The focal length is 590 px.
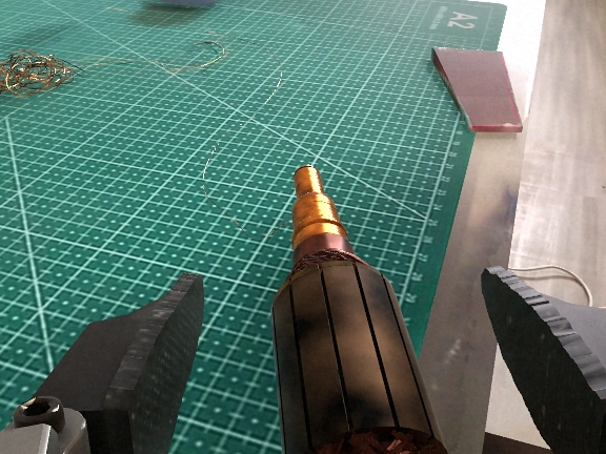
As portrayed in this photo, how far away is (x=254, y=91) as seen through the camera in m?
0.297

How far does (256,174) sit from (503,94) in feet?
0.426

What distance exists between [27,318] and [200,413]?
0.210 feet

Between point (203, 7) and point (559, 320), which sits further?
point (203, 7)

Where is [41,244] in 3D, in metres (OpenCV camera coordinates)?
(-0.088, 0.006, 0.201)

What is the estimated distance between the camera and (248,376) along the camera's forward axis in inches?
6.10

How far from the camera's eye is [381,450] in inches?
4.13

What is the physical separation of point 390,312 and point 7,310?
115 millimetres

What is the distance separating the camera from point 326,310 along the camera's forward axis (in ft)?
0.428

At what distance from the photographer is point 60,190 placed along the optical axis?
228mm

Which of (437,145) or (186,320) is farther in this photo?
(437,145)

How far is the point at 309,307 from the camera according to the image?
5.21 inches

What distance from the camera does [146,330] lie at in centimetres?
9.3

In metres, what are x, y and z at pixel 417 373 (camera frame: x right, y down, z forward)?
(0.024, 0.031, 0.123)

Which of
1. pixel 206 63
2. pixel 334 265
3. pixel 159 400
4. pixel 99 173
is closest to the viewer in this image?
pixel 159 400

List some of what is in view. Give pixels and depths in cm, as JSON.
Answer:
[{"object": "rotor", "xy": [372, 403], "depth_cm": 11.0}, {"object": "thin copper wire", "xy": [17, 75], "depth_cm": 30.2}]

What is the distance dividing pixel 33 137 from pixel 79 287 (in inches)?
4.32

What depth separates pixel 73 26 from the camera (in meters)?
0.380
